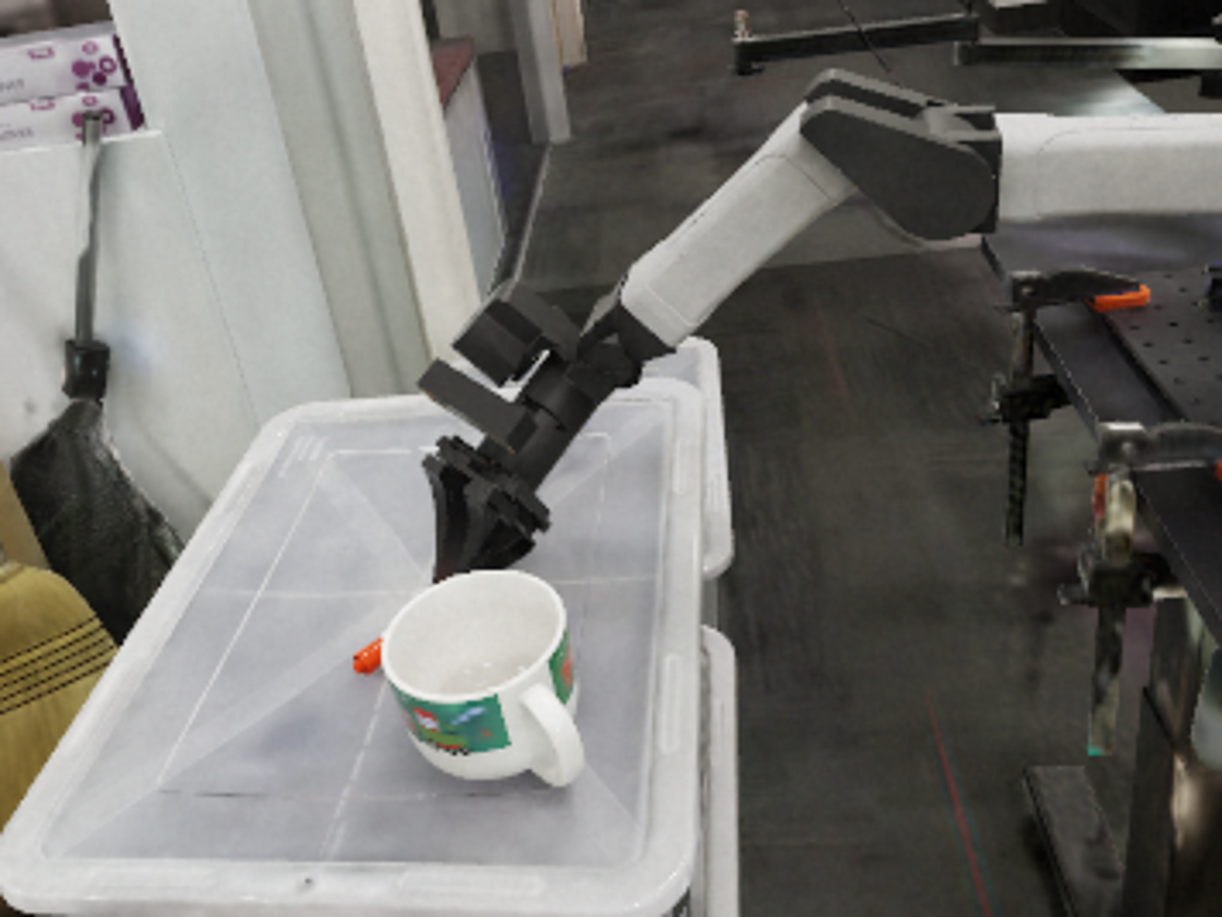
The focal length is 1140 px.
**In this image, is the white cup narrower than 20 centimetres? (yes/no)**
yes

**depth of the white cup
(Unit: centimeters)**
78.6 centimetres

